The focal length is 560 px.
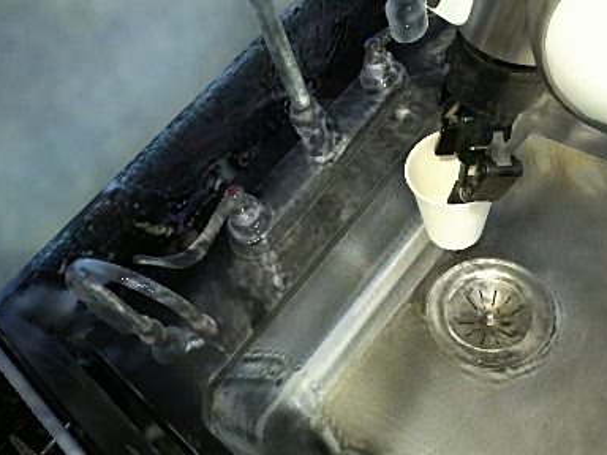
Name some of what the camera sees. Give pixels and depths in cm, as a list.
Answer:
- faucet handle (237,193): 47.6 cm
- sink strainer (486,302): 61.1 cm

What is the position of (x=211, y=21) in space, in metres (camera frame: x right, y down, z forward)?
(-0.082, -0.183, 0.494)

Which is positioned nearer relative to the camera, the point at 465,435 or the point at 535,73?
the point at 535,73

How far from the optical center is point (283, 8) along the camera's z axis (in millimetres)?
552

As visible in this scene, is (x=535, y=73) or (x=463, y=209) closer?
(x=535, y=73)

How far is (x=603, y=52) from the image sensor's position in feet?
0.683

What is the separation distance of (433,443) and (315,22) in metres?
0.427

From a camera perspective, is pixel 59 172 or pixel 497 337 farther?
pixel 497 337

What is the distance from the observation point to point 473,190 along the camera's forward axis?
0.434m

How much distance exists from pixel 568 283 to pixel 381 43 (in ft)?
1.010

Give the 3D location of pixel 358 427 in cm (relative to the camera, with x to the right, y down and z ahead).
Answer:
(5.4, 19.8, 55.2)

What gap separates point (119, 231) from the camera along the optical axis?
495mm

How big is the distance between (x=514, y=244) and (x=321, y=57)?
11.49 inches

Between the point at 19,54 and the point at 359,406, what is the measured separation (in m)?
0.432

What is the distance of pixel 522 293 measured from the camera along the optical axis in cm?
58.8

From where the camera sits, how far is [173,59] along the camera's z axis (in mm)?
482

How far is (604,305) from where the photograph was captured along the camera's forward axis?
55.2 cm

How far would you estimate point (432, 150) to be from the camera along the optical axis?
0.546 meters
